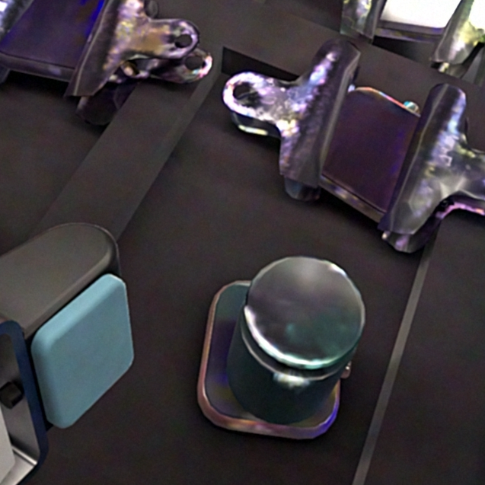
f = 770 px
What's the camera's distance to the weight at (323,324)? Round it. Reply in plain English.
Approximately 18 cm.
What would you say the width of the weight at (323,324) is? Round it. Reply in plain English.
3 cm or so.
